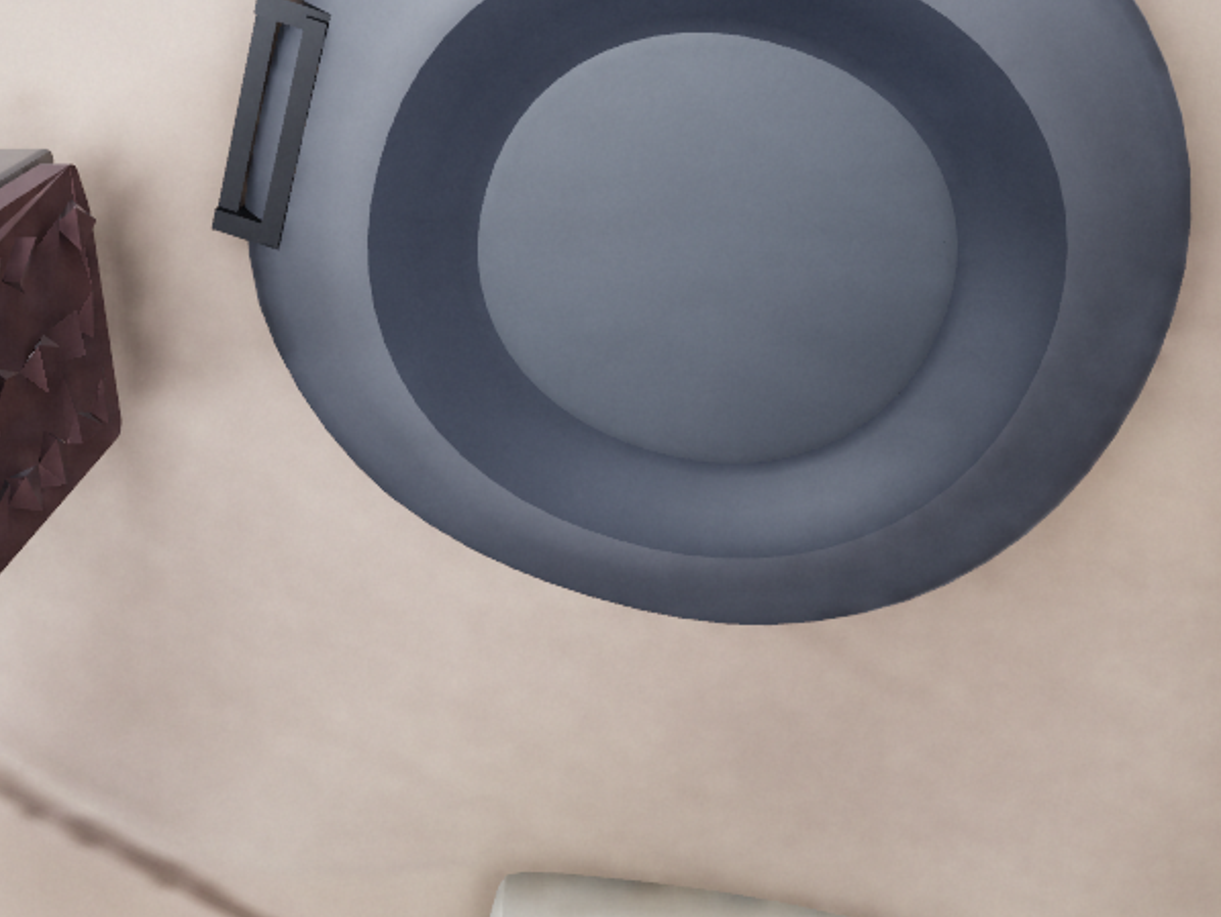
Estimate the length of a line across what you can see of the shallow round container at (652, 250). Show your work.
Real span ≈ 6.7 cm
Opposite edges: (239, 98), (1179, 286)
Apparent span = √((1179 − 239)² + (286 − 98)²) = 959 px
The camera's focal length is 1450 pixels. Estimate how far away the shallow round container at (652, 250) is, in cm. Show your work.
Depth = focal length × real span / apparent span = 1450 × 6.7 / 959 = 10.1 cm
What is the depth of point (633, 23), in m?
0.096
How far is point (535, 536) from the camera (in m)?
0.112
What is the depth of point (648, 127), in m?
0.099
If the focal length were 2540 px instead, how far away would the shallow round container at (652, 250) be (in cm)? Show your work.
Depth = focal length × real span / apparent span = 2540 × 6.7 / 959 = 17.7 cm
